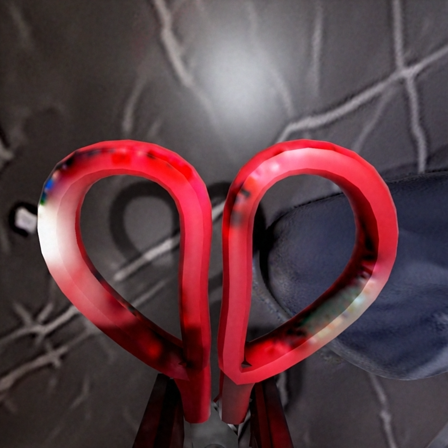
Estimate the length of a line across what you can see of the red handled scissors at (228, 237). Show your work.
True size ≈ 6.0 cm
Opposite edges: (109, 337), (339, 146)
Apparent size = √((339 - 109)² + (337 - 146)²) = 299 px
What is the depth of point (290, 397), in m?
0.169
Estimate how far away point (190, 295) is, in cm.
5.9
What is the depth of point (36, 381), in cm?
15.4
